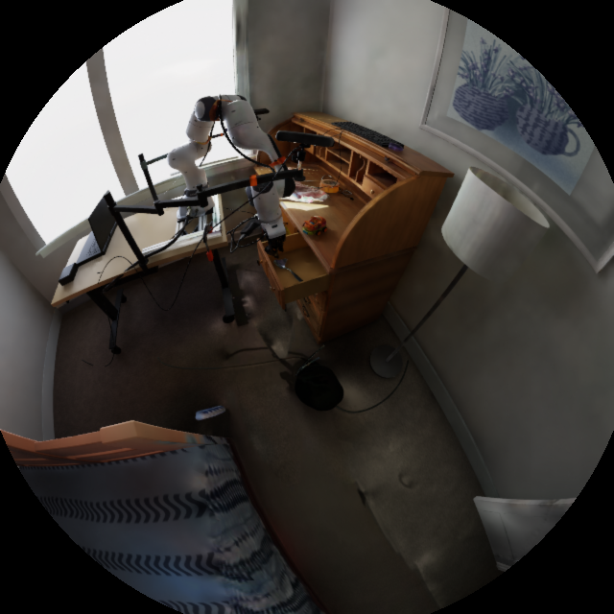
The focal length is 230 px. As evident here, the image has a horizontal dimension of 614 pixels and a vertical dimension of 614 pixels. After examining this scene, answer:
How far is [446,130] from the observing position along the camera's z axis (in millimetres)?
634

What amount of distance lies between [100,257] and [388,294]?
1.767m

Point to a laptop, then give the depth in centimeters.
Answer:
(101, 236), 88.0 centimeters

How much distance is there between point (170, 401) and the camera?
122.0cm

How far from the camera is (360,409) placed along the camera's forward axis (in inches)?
50.24

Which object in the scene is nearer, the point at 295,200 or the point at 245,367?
the point at 295,200

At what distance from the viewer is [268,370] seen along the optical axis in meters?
1.395

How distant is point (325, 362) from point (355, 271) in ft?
2.271

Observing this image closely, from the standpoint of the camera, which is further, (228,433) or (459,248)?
(228,433)

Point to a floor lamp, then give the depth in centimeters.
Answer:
[479,211], 43.2 centimeters

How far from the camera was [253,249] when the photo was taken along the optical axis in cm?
199.9

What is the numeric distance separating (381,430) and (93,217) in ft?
6.761

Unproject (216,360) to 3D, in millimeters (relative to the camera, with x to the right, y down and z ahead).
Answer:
(-605, 355, 1410)

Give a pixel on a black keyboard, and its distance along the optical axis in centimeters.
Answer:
(385, 141), 76.3 centimeters

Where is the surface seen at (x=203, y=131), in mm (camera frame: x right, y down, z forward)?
(-428, -727, 681)

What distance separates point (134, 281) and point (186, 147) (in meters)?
1.588

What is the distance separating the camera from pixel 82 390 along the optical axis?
44.28 inches

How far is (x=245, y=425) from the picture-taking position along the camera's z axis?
1191mm

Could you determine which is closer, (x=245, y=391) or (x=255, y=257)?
(x=245, y=391)

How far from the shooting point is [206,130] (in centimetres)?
68.7
